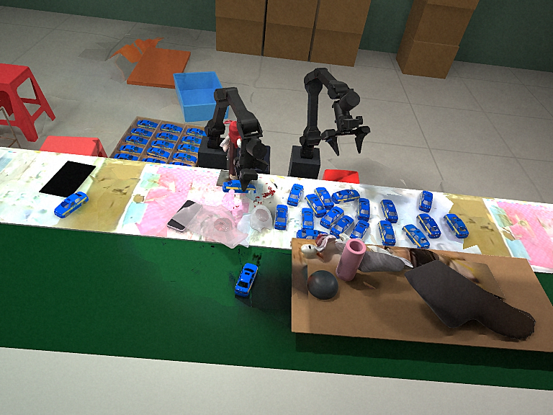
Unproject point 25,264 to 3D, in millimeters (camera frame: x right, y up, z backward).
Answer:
(-860, -194, -1288)

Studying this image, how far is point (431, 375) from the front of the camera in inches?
45.63

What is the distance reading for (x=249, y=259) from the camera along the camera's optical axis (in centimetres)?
140.1

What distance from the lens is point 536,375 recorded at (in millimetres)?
1196

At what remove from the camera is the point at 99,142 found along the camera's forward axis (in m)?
2.20

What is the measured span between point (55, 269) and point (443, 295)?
4.186ft

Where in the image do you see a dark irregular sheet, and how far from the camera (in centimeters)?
(466,301), 118.0 centimeters

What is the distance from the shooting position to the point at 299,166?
6.081 ft

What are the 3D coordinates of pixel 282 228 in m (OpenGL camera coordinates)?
(0.024, -0.082, -1.500)

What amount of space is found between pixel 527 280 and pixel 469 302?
1.236 ft

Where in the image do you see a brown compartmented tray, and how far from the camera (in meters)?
(177,143), 2.157 meters

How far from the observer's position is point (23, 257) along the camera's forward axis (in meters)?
1.30

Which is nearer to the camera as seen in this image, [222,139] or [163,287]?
[163,287]

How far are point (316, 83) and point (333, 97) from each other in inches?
10.25

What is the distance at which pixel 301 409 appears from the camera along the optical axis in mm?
1044

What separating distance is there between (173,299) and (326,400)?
57.2 cm

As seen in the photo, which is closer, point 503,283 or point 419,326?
point 419,326

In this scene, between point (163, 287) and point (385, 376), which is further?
point (163, 287)

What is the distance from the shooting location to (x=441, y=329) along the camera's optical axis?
1204mm
